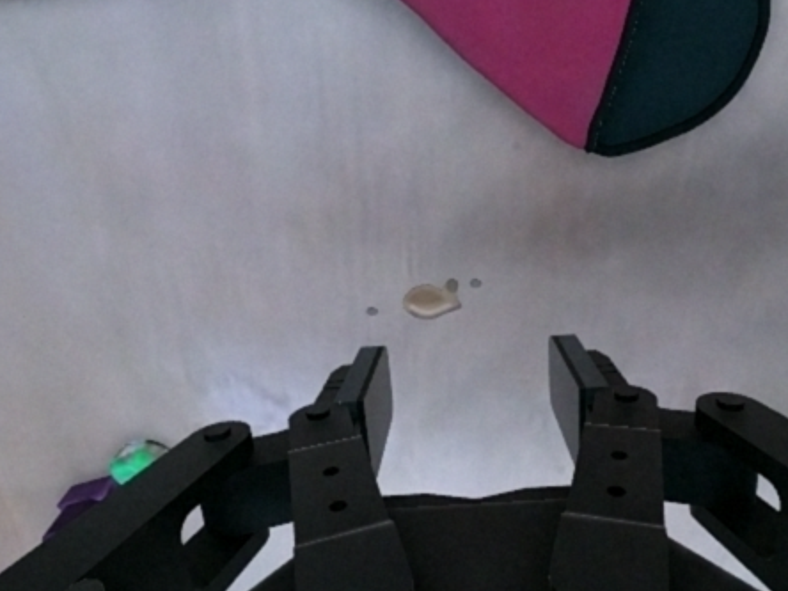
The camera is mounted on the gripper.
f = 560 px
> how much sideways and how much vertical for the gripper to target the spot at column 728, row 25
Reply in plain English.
The lateral and vertical move bringing the gripper in line with the spot at column 728, row 25 is 10.5 cm right and 10.7 cm up.
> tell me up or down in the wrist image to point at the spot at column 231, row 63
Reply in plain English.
Aiming the end effector at the spot at column 231, row 63 requires, in the camera image, a move up.
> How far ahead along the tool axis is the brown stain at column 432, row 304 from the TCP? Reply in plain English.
For the fingertips to be even with the brown stain at column 432, row 304, the arm must advance 13.1 cm.
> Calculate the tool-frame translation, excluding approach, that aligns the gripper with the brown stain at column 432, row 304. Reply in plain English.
To center the brown stain at column 432, row 304 on the tool axis, the gripper moves 1.6 cm left and 1.7 cm down.
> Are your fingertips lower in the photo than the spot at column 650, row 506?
No.
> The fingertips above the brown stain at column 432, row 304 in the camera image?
No.
